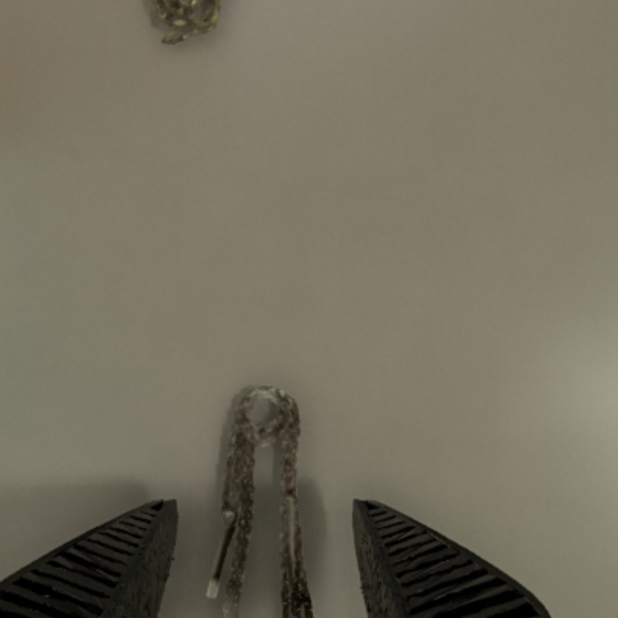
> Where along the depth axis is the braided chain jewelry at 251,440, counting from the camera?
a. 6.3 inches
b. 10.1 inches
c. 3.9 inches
a. 6.3 inches
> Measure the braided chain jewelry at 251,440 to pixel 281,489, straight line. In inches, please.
0.6 inches
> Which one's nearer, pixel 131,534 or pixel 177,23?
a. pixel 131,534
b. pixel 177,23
a. pixel 131,534
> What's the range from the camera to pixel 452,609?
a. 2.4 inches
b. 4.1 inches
b. 4.1 inches
